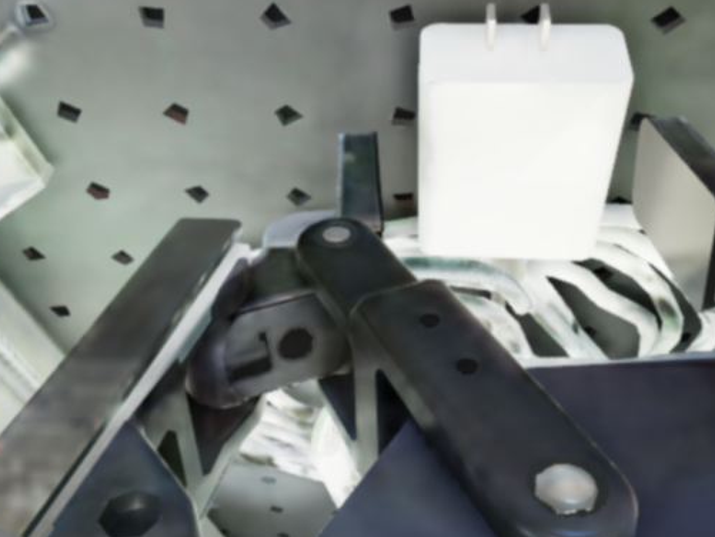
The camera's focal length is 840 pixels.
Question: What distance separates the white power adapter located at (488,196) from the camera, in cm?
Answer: 16.9 centimetres

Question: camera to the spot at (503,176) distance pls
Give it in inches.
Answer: 6.5 inches

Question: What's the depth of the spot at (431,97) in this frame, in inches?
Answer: 6.0 inches

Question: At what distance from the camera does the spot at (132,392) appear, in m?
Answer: 0.091 metres

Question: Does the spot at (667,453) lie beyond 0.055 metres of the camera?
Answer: yes

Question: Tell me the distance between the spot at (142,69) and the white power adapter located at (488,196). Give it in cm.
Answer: 7.8 centimetres

